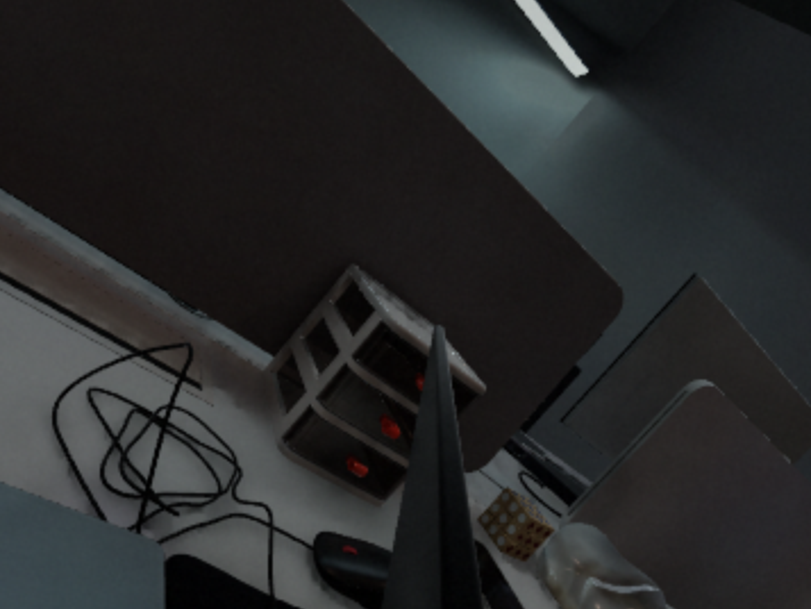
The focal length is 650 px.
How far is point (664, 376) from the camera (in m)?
1.38
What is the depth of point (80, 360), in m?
0.47
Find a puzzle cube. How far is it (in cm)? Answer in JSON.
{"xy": [519, 535], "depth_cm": 78.9}
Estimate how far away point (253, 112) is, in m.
0.61
